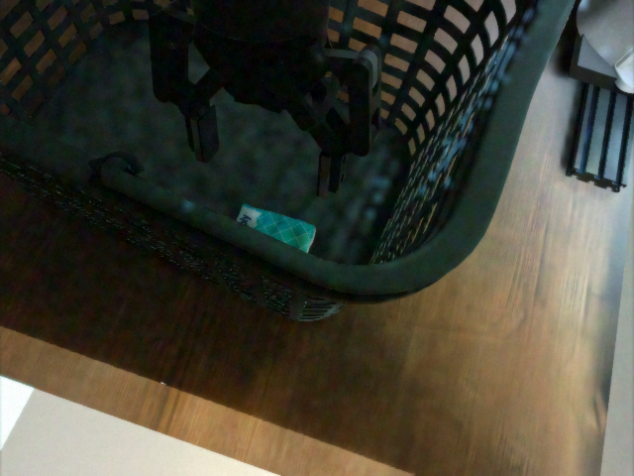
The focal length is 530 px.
What distance is the spot at (222, 144) from the camera at?
Options: 1.552 meters | 0.921 meters | 0.547 meters
Answer: 0.547 meters
What distance is the spot at (208, 47) from the camera at?
Options: 0.154 meters | 0.310 meters | 0.219 meters
Answer: 0.310 meters
What distance is the spot at (28, 180) from the camera at?
Options: 0.214 meters | 0.424 meters | 0.108 meters | 0.842 meters
Answer: 0.424 meters
What distance is the spot at (572, 65) from the camera at?
Options: 1.639 meters | 0.625 meters | 1.012 meters
Answer: 0.625 meters
What distance is the spot at (411, 305) from the camera at?
Options: 0.245 meters | 0.528 meters | 0.053 meters | 0.114 meters
Answer: 0.528 meters
What distance is the spot at (157, 75) from the camera at?
Options: 0.538 meters | 0.338 meters | 0.856 meters | 1.361 meters
Answer: 0.338 meters
